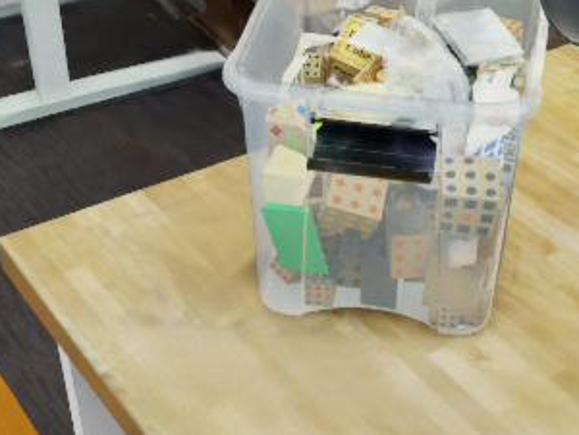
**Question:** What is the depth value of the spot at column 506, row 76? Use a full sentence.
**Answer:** The spot at column 506, row 76 has a depth from the camera of 1.24 m.

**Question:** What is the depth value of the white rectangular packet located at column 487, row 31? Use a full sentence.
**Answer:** The white rectangular packet located at column 487, row 31 has a depth from the camera of 1.34 m.

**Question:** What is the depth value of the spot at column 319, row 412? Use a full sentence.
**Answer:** The spot at column 319, row 412 has a depth from the camera of 1.11 m.

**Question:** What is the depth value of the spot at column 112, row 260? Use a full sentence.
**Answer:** The spot at column 112, row 260 has a depth from the camera of 1.31 m.

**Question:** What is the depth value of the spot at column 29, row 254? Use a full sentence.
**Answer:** The spot at column 29, row 254 has a depth from the camera of 1.32 m.

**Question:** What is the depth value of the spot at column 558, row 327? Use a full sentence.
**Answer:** The spot at column 558, row 327 has a depth from the camera of 1.21 m.

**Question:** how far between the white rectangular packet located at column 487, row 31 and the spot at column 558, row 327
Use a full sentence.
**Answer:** As the crow flies, the white rectangular packet located at column 487, row 31 to the spot at column 558, row 327 is 0.36 m.

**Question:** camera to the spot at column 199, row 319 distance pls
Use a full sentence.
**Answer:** The depth at the spot at column 199, row 319 is 1.23 m.

